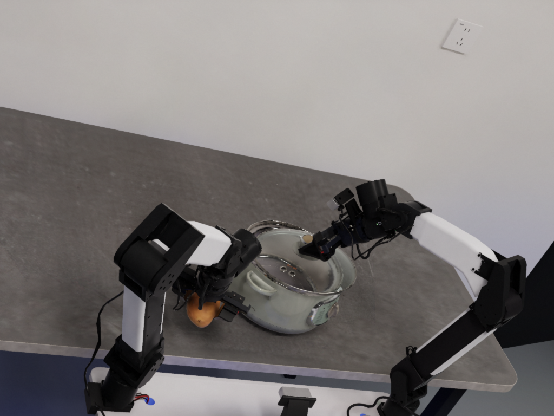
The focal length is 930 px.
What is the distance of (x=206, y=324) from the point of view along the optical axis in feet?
5.972

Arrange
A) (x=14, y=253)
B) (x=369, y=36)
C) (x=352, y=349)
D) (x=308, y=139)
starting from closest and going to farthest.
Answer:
(x=14, y=253), (x=352, y=349), (x=369, y=36), (x=308, y=139)

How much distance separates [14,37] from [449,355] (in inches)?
47.74

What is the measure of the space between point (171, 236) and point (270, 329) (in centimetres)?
61.3

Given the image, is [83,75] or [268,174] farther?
[268,174]

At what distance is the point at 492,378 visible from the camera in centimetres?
221.3

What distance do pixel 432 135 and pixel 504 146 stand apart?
259mm

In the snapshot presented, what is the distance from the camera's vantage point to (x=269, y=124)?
2517 mm

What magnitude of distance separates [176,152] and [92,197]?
0.359m

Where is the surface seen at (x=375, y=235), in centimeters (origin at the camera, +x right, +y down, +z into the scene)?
(19.8, 5.5, 188.5)

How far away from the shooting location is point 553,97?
107.60 inches

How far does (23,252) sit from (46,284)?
9.6 centimetres

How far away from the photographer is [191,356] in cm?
185.2

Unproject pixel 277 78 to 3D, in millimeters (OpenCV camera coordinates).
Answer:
(2, -337, 2427)

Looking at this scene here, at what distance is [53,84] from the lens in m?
2.263

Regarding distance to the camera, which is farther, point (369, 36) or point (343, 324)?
point (369, 36)

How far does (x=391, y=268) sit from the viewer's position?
94.97 inches

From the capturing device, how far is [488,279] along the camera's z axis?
1.693 m

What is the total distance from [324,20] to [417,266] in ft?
2.248

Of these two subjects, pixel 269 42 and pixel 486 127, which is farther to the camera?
pixel 486 127

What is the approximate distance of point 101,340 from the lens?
5.858 feet

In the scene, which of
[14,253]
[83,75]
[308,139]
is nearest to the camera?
[14,253]

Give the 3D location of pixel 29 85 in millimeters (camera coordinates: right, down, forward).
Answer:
(-596, -294, 2248)
